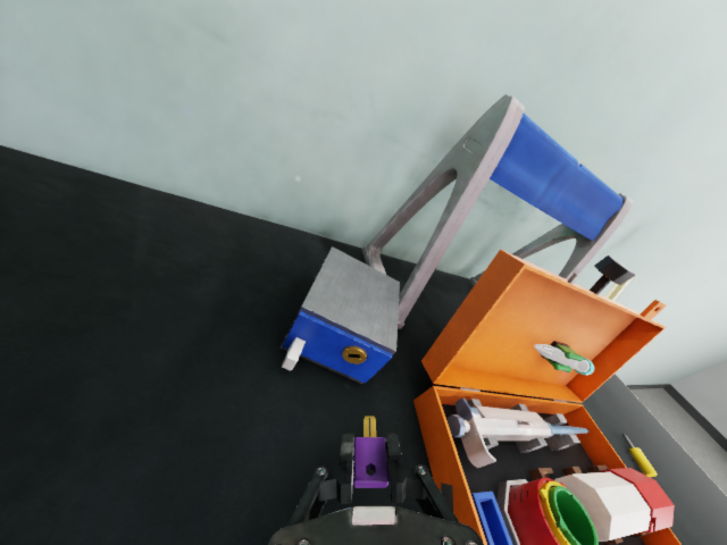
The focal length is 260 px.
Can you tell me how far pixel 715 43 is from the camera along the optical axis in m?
0.35

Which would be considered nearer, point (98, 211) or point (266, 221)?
point (98, 211)

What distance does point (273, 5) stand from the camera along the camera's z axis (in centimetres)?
24.1

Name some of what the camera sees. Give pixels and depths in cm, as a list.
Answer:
- red beaker (527,496): 22.3 cm
- cabinet (343,332): 22.1 cm
- green beaker (561,497): 22.8 cm
- key (366,450): 17.1 cm

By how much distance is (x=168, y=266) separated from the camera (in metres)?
0.26

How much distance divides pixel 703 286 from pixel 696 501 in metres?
1.03

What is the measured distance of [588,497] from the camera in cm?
24.0

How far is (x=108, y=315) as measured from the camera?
0.20 metres

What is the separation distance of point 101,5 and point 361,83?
0.773ft

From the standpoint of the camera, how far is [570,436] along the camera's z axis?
307 mm

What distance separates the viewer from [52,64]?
9.36 inches

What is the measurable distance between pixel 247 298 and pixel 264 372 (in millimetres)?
85

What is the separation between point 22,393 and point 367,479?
8.38 inches

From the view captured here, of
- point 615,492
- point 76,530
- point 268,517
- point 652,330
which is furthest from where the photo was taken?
point 652,330

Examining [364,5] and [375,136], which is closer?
[364,5]

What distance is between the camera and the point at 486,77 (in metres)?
0.32

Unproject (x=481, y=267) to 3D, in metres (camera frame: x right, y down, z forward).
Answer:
(0.274, -0.012, 0.598)

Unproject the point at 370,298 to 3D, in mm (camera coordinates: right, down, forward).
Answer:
(8, 26, 264)
